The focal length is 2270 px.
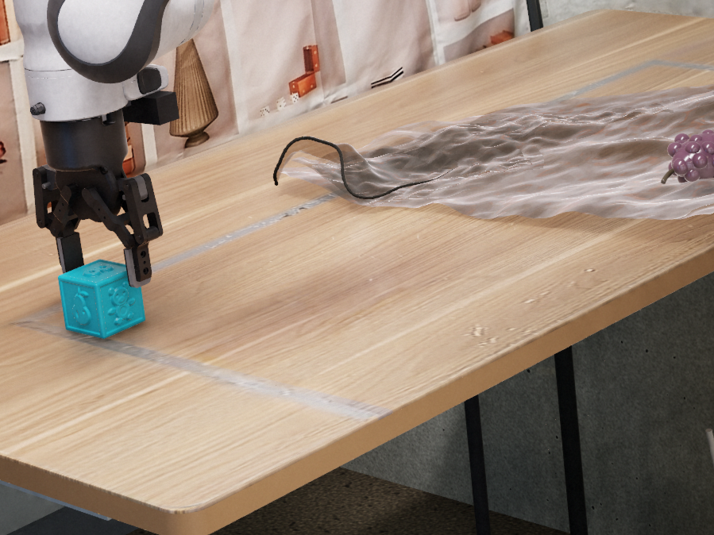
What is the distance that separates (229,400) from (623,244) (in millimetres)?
480

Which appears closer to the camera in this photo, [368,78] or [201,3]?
[201,3]

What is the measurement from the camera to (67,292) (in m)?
2.10

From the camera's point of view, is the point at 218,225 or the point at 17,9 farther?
the point at 218,225

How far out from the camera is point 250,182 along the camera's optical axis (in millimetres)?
2526

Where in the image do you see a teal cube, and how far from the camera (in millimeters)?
[98,313], 2072 millimeters

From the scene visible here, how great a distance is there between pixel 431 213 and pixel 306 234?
0.13 metres

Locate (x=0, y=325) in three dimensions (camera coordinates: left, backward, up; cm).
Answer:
(33.8, -215.0, -5.5)

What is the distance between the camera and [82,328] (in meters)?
2.10

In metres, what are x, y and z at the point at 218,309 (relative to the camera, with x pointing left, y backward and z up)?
(0.130, -2.132, -0.039)

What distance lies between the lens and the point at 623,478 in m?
3.44

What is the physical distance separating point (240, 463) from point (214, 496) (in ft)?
0.20

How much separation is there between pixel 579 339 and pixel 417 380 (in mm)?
190

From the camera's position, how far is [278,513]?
373.8 cm

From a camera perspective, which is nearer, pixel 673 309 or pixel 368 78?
pixel 368 78

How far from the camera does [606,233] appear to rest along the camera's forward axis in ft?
7.30

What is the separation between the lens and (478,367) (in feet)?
6.32

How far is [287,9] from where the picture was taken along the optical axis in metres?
2.74
